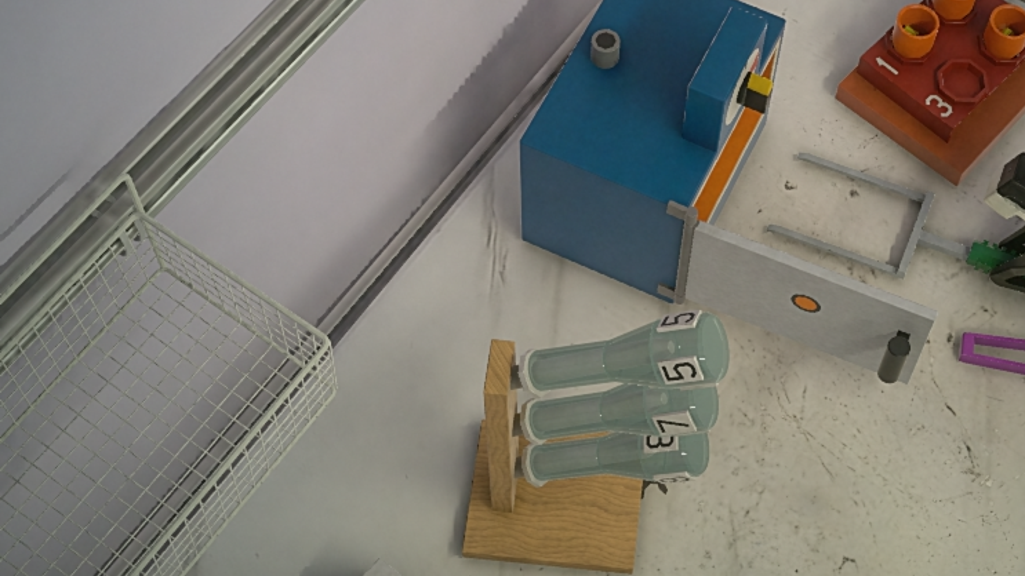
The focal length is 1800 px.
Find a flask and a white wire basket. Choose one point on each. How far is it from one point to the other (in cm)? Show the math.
Flask: pixel (698, 358), depth ≈ 112.1 cm
White wire basket: pixel (117, 233), depth ≈ 104.0 cm
Offset across the image ≈ 34.4 cm
Depth offset = 112.1 − 104.0 = 8.1 cm
Distance = √(offset across the image² + depth offset²) = √(34.4² + 8.1²) = 35.3 cm
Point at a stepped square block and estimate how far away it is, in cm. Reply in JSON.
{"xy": [987, 113], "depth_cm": 157.2}
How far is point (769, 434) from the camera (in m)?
1.44
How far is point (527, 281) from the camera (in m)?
1.48
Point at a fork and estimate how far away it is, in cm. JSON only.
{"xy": [989, 256], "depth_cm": 149.8}
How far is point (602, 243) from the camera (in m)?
1.44
